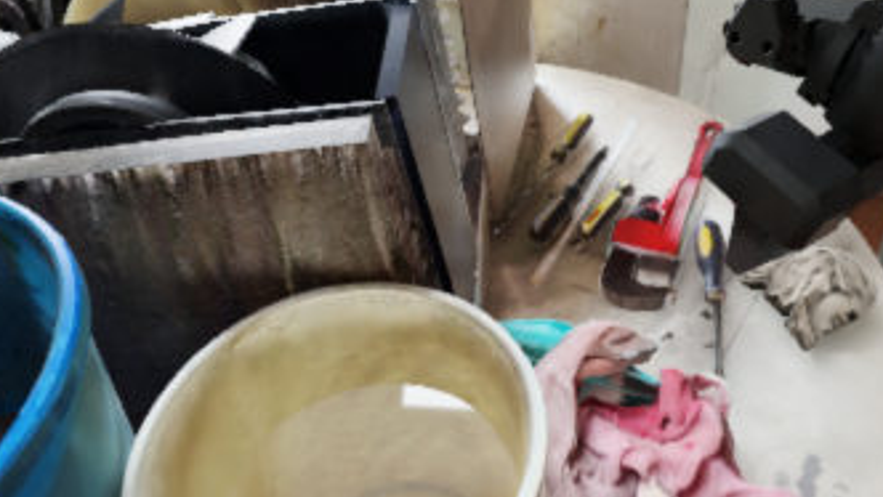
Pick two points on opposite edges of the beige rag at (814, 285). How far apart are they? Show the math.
Physical size ≈ 7.5 cm
Edge pixels: (778, 310), (855, 258)
Apparent size = sqrt((855 - 778)^2 + (310 - 258)^2) = 93 px
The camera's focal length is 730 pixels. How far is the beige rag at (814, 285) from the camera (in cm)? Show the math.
Distance = focal length * physical size / apparent size = 730 * 7.5 / 93 = 58.9 cm
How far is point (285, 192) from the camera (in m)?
0.378
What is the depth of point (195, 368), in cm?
38.0
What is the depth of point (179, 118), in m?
0.404
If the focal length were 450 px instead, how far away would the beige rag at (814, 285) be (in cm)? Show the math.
Distance = focal length * physical size / apparent size = 450 * 7.5 / 93 = 36.3 cm
